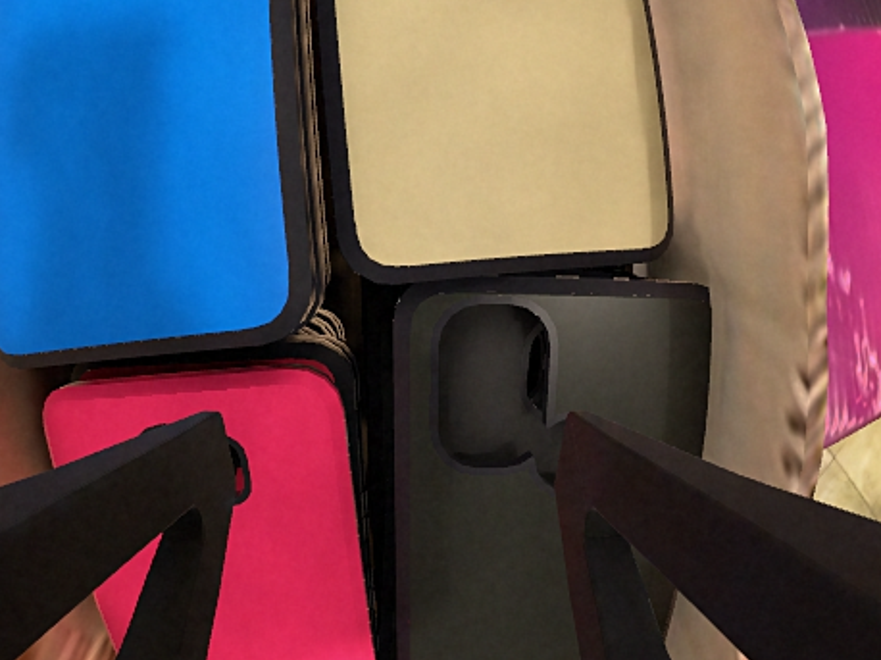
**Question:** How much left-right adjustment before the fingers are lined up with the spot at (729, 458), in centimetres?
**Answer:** The lateral move that lines the hand up with the spot at (729, 458) is 7.3cm to the right.

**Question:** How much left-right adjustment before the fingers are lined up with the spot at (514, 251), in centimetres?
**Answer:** The lateral move that lines the hand up with the spot at (514, 251) is 2.3cm to the right.

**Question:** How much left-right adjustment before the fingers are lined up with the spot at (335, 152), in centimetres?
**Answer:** The lateral move that lines the hand up with the spot at (335, 152) is 1.2cm to the left.

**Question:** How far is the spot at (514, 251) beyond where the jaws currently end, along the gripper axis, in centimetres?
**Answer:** The axial distance from the jaws to the spot at (514, 251) is 3.9cm.

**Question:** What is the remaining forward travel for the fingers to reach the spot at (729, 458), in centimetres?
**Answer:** Ignoring sideways offset, the spot at (729, 458) is ahead of the fingertips along the gripper's axis by 2.1cm.

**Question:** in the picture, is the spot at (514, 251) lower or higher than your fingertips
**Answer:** In the picture, the spot at (514, 251) appears higher than the fingertips.

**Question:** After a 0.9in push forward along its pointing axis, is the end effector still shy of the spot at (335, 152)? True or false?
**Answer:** true

